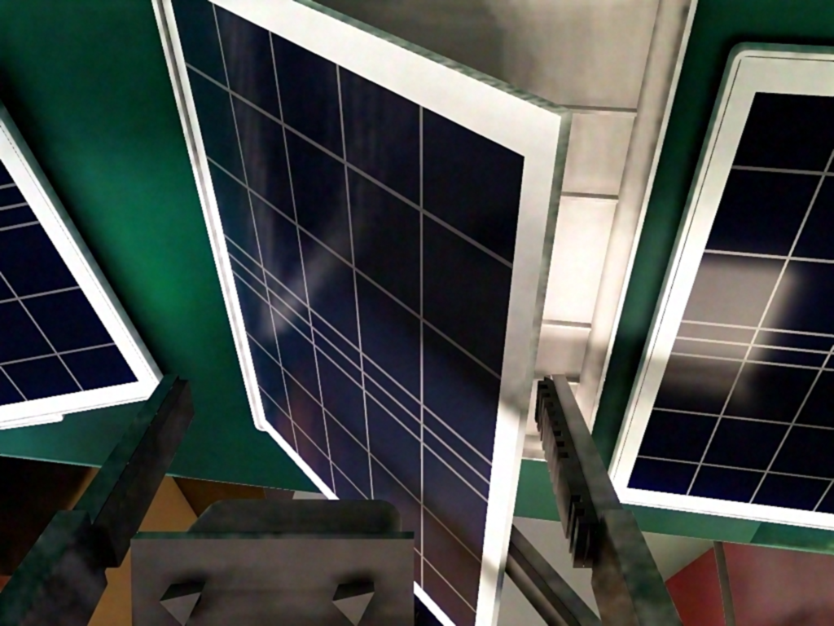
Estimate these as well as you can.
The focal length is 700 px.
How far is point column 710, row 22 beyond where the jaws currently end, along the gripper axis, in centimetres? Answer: approximately 7 centimetres
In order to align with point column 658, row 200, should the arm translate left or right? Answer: right
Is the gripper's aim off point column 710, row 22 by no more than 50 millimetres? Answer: no
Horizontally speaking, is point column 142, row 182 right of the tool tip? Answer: no
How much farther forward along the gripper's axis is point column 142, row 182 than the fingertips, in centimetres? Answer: approximately 11 centimetres
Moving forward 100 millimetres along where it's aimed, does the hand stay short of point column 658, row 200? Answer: no
